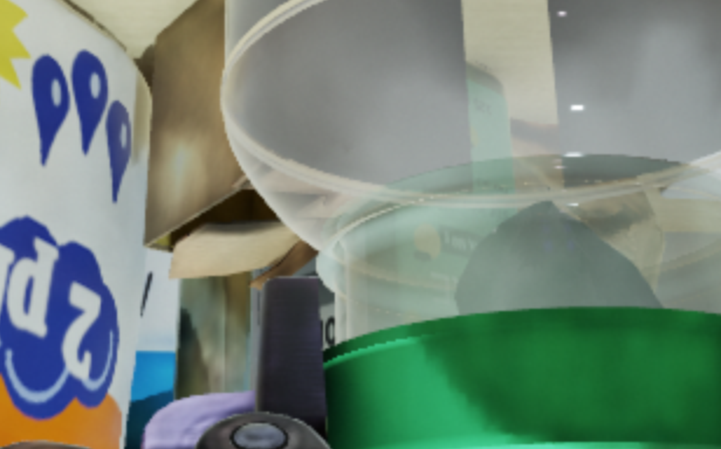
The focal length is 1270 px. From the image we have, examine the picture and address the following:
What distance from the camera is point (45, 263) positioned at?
0.42 meters

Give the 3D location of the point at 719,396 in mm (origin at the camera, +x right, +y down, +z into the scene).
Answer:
(36, 17, 133)

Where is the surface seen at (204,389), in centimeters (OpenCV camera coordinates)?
(-7.0, 7.4, 57.5)

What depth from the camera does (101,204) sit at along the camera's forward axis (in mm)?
463

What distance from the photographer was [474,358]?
13.3 cm

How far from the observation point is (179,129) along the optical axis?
45.4 cm

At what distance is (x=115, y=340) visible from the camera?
0.48m

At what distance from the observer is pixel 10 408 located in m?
0.40

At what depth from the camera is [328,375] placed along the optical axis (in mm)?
147

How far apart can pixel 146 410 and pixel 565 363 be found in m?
0.44

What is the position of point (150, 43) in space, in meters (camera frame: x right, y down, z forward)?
(-0.083, -0.072, 0.495)

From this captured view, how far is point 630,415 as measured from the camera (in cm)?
12.9

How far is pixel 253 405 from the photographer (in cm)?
13.5
